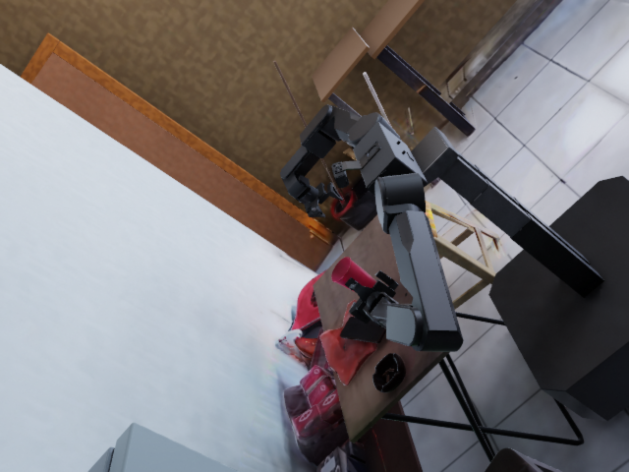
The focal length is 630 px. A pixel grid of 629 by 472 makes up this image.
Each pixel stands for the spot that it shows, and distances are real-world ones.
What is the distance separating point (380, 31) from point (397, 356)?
6.842 ft

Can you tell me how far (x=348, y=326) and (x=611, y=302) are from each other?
0.78m

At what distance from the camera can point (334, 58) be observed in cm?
341.2

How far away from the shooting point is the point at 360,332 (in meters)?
1.87

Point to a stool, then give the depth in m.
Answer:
[464,258], 2.474 m

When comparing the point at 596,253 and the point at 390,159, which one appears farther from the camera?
the point at 596,253

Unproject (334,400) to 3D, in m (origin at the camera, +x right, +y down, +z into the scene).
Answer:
(0.068, 0.553, 2.114)

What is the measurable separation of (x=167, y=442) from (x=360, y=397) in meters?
0.92

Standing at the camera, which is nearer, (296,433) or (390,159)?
(390,159)

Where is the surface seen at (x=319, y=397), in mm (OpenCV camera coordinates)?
(19, 573, 2228)

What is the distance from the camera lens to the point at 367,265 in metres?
2.13

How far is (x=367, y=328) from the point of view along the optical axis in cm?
186.6

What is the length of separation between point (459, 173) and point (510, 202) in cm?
18.1

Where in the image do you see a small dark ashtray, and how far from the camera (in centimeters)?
[401,370], 163.7 centimeters

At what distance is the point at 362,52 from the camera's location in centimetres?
308.2

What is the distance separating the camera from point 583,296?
1934 millimetres

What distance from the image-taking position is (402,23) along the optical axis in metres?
3.08

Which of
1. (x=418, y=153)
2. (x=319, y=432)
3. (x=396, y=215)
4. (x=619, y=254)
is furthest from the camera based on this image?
(x=319, y=432)

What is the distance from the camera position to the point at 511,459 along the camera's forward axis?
159.6 cm
